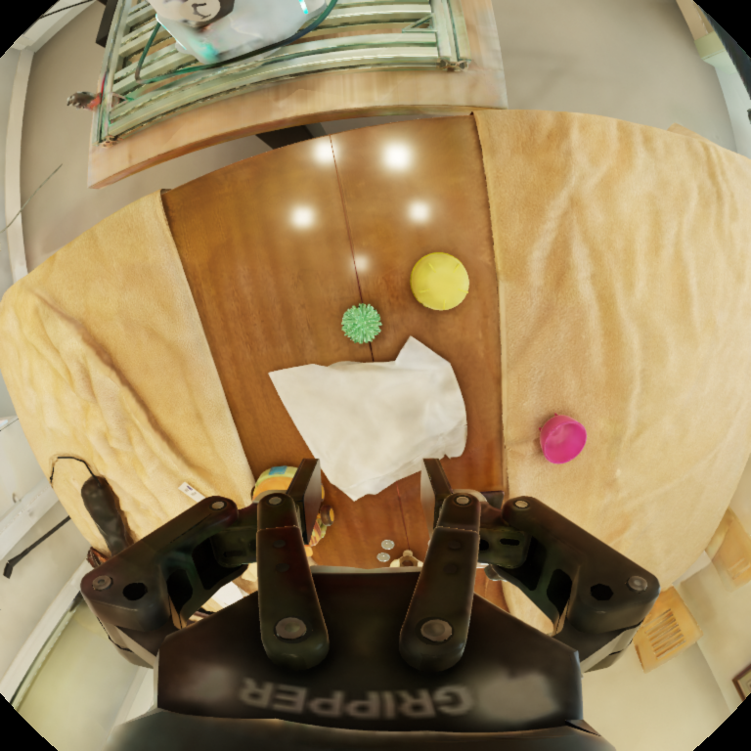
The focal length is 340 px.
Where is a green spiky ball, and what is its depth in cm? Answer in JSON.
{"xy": [358, 323], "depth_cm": 31.6}
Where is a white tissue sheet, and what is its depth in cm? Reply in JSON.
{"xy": [385, 412], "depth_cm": 37.7}
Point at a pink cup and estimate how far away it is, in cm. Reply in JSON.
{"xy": [561, 447], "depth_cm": 37.8}
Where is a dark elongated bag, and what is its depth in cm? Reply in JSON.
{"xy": [109, 522], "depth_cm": 43.0}
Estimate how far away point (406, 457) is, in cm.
39.9
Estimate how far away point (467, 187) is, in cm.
29.5
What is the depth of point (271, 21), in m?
0.195
